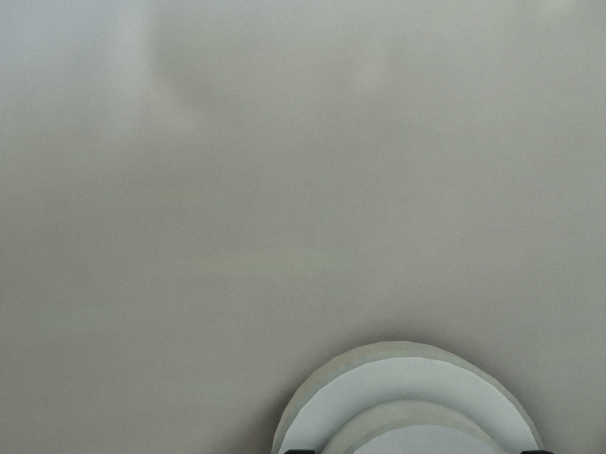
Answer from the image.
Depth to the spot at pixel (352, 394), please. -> In camera coordinates, the spot at pixel (352, 394) has a depth of 95 millimetres.
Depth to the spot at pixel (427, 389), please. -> In camera coordinates, the spot at pixel (427, 389) has a depth of 95 millimetres.
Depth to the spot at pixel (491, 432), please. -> In camera coordinates, the spot at pixel (491, 432) has a depth of 94 millimetres.
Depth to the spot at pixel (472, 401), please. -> In camera coordinates, the spot at pixel (472, 401) has a depth of 95 millimetres.
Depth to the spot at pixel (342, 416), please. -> In camera coordinates, the spot at pixel (342, 416) has a depth of 94 millimetres.
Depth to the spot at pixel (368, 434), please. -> In camera coordinates, the spot at pixel (368, 434) has a depth of 82 millimetres.
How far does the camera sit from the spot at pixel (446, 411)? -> The estimated depth of the spot at pixel (446, 411) from the camera is 88 millimetres.
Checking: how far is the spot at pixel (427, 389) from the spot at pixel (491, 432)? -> The vector from the spot at pixel (427, 389) to the spot at pixel (491, 432) has a length of 8 millimetres.
